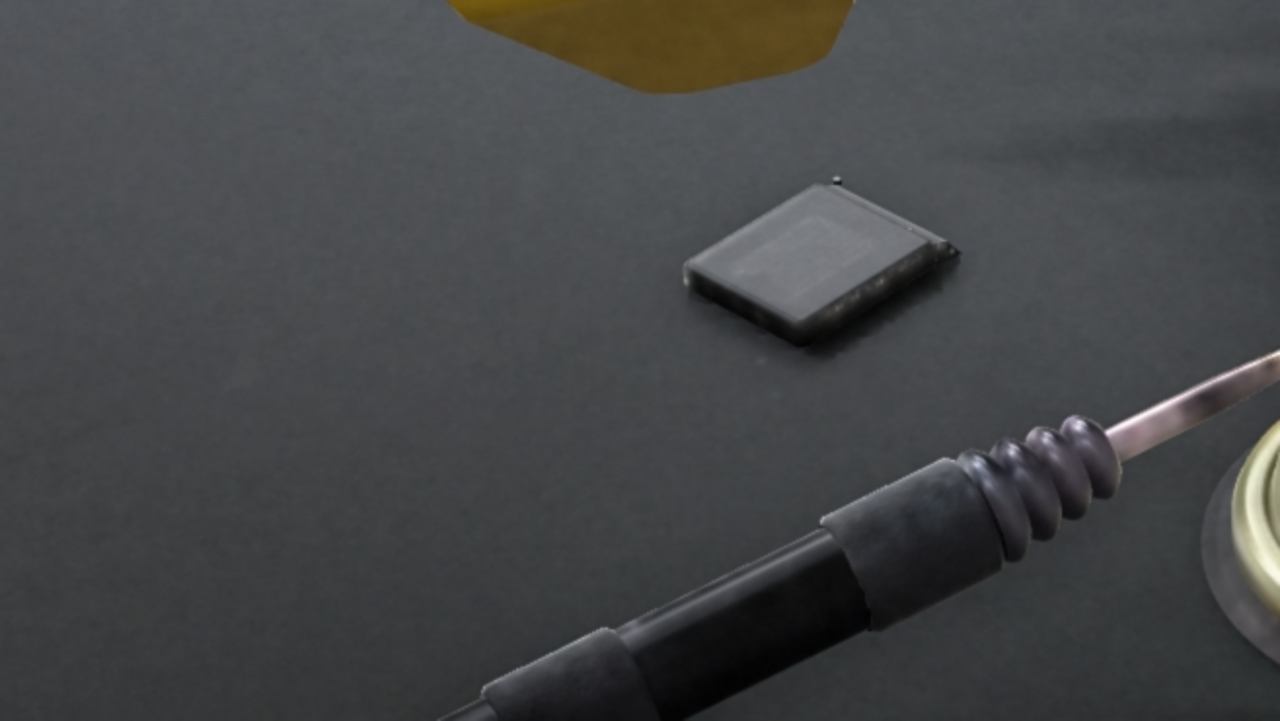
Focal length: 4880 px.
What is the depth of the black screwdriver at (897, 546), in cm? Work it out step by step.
True size ≈ 1.4 cm
Edges: (871, 493), (929, 609)
Size in pixels = √((929 - 871)² + (609 - 493)²) = 130 px
Depth = focal length · true size / size in pixels = 4880 · 1.4 / 130 = 52.6 cm
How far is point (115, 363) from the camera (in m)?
0.60
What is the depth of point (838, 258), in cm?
61.1
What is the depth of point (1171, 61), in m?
0.66
